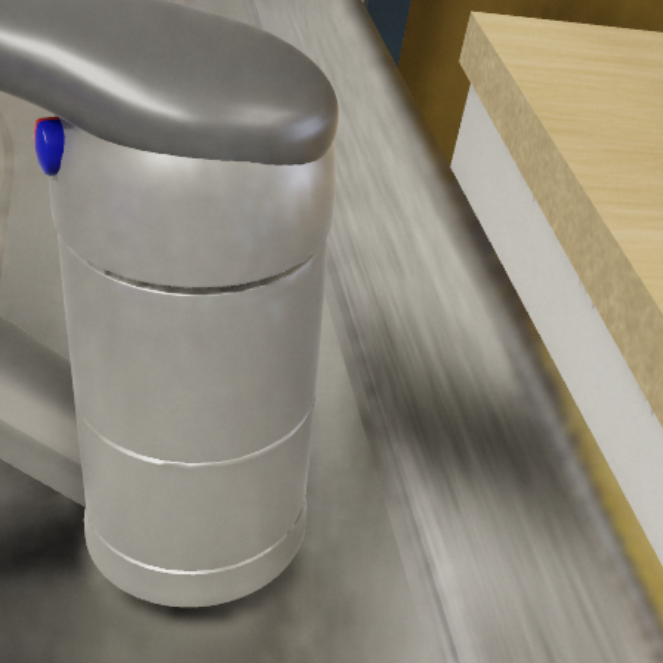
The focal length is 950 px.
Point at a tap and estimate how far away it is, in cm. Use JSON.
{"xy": [209, 241], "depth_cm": 13.3}
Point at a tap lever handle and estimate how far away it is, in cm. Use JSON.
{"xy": [185, 107], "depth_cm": 12.7}
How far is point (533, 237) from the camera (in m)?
0.38
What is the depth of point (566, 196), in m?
0.35
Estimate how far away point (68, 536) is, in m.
0.19
